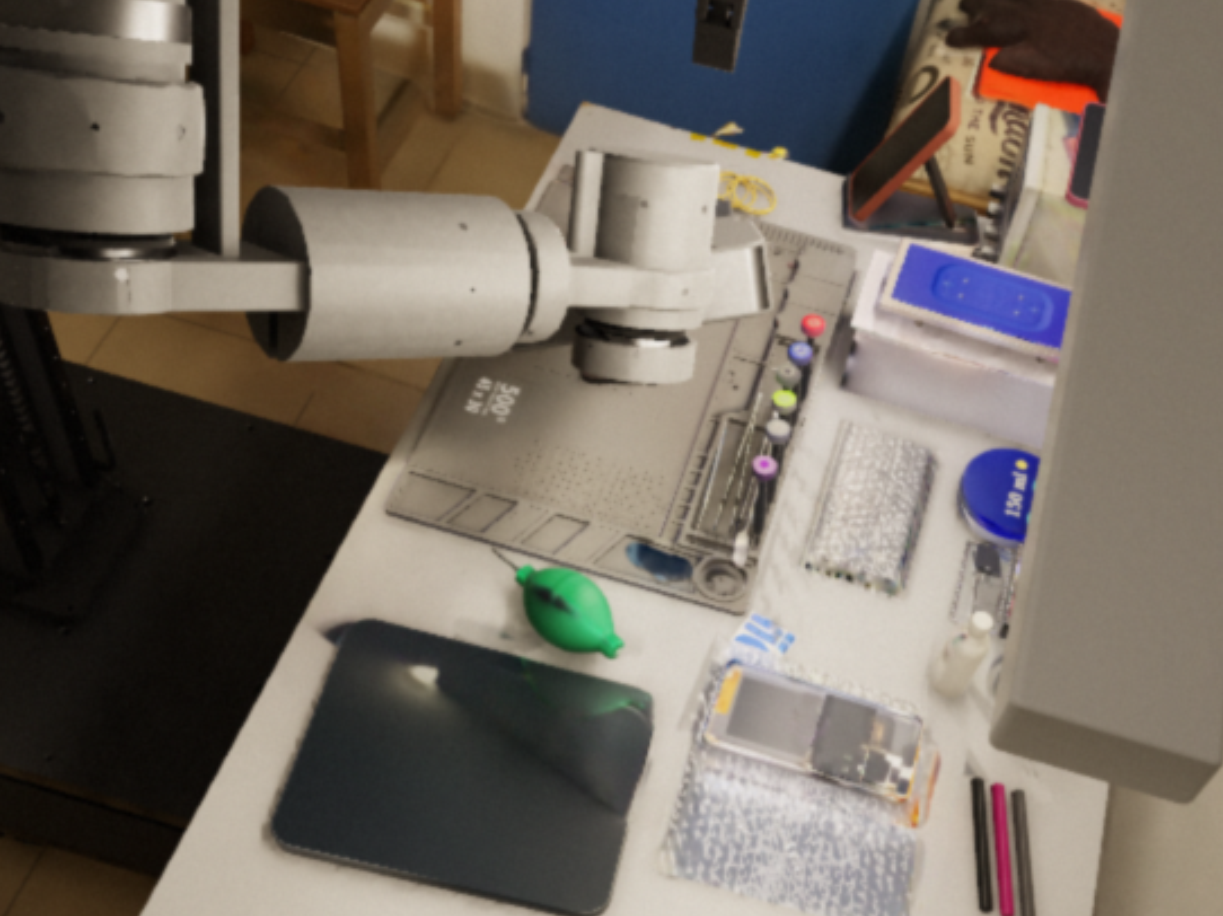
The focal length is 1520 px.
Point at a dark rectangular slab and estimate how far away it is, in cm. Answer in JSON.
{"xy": [535, 786], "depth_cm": 109.5}
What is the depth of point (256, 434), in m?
1.80
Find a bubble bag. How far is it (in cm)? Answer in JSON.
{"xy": [838, 876], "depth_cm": 110.0}
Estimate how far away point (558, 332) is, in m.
0.93
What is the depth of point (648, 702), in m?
1.15
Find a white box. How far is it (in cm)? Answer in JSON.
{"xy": [908, 362], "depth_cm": 132.2}
